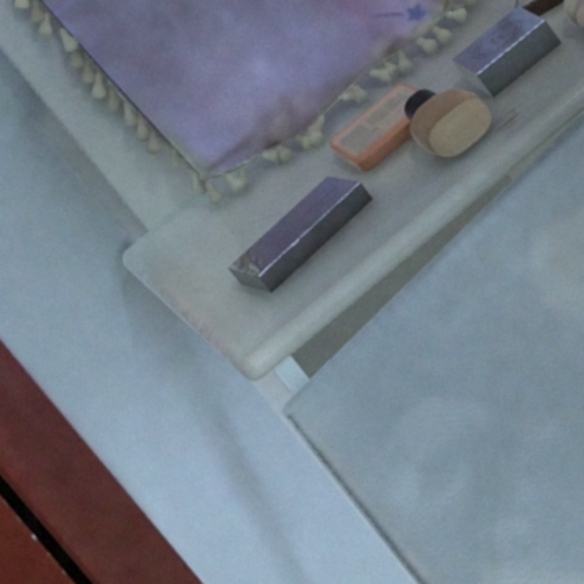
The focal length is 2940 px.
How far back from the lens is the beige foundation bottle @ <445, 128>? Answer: 2.04 meters.
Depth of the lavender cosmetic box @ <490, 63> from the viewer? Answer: 2.10 meters.
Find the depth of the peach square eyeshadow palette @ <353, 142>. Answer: 2.17 meters.
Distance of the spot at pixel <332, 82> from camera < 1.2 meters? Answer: No.
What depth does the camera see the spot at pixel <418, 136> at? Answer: 2.07 meters.
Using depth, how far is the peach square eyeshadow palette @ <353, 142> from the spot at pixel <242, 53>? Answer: 0.14 meters.
